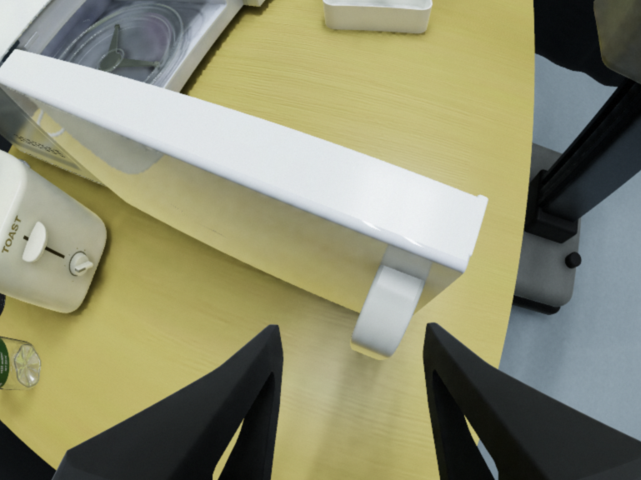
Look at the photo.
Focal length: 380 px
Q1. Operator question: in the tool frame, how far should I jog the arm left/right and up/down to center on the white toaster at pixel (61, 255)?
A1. Left by 0.301 m, down by 0.081 m

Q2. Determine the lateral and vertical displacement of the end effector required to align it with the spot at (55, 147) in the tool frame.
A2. Left by 0.338 m, up by 0.017 m

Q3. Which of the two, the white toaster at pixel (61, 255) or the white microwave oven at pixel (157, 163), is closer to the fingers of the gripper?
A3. The white microwave oven

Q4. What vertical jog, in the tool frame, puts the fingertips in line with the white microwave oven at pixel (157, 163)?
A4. Up by 0.035 m

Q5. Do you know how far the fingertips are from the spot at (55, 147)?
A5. 0.424 m

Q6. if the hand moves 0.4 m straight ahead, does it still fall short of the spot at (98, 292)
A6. Nope

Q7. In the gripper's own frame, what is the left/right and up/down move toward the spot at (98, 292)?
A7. Left by 0.301 m, down by 0.153 m

